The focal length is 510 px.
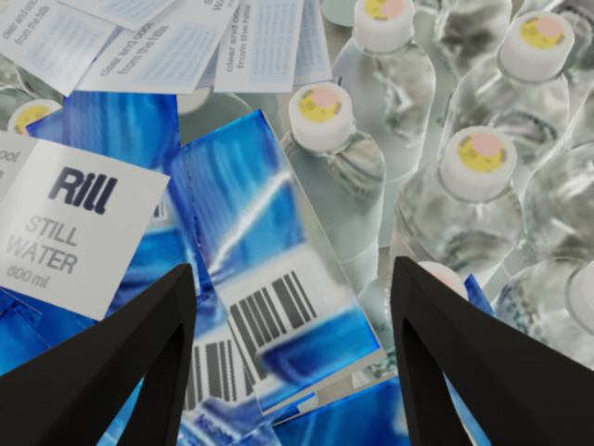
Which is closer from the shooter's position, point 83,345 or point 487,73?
point 83,345

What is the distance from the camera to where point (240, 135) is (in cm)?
21.2

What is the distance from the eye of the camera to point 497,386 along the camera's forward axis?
0.211 feet

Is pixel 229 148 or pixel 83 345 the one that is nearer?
pixel 83 345

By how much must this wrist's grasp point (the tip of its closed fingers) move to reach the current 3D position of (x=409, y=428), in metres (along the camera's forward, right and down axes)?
(-0.017, 0.025, 0.029)

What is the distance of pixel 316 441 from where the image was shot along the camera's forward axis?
17.0cm

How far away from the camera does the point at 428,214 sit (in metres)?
0.236

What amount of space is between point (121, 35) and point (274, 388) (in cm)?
16.7

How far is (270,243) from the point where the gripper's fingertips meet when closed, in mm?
67

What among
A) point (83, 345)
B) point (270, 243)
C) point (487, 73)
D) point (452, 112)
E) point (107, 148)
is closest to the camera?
point (83, 345)

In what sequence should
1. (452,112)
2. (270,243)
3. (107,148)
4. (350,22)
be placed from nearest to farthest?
1. (270,243)
2. (107,148)
3. (452,112)
4. (350,22)

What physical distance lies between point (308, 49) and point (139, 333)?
0.569 ft

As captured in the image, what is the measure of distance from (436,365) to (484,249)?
0.459 ft

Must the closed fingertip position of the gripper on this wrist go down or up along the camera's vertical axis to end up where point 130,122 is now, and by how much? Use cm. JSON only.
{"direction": "up", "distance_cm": 5.7}

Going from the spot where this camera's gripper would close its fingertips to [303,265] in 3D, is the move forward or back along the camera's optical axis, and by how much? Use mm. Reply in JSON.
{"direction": "forward", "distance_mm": 62}

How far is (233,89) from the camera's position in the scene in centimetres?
21.4

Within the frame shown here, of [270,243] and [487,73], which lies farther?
[487,73]

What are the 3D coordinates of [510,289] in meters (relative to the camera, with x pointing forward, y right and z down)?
(0.233, 0.096, 0.030)

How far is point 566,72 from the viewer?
0.925 ft

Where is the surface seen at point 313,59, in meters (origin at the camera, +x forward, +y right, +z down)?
(0.225, 0.007, -0.071)

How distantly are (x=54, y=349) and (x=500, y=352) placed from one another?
6.5cm

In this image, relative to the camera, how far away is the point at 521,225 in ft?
0.795

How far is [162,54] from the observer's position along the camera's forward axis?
0.733ft

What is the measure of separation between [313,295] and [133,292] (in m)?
0.065

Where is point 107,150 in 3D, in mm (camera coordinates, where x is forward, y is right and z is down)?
(213, -79, -30)

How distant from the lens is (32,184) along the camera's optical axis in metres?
0.183

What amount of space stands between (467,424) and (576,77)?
0.683ft
